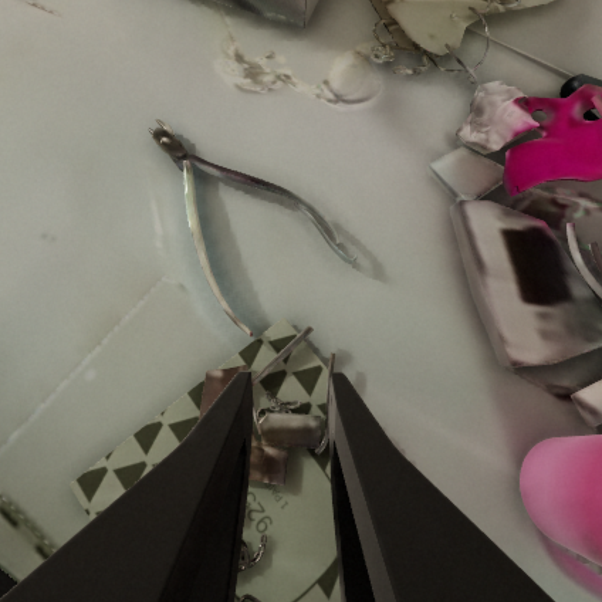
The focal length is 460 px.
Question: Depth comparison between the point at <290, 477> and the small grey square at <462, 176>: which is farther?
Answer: The small grey square at <462, 176> is the more distant one.

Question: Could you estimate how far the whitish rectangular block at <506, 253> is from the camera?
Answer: Looks like 0.181 meters.

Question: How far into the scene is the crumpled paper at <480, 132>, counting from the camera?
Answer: Around 0.190 meters.

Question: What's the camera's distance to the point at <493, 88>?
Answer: Around 0.198 meters.

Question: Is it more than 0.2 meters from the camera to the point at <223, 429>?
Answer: no

